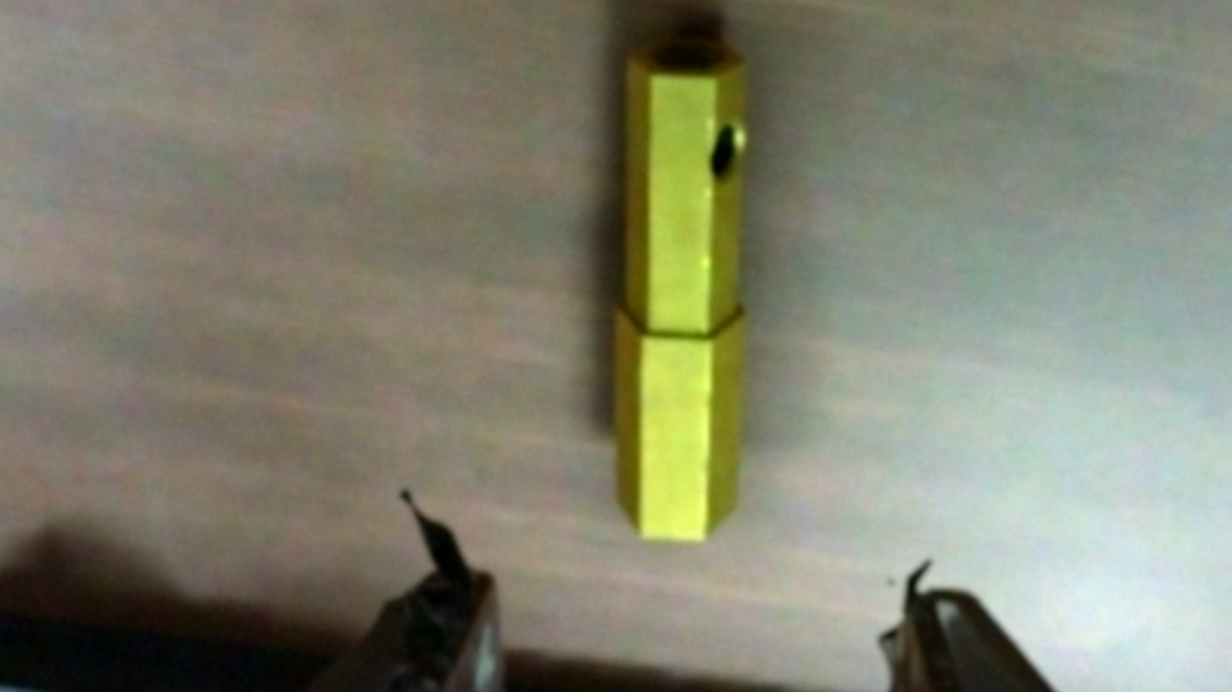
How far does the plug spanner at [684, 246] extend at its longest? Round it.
3 inches
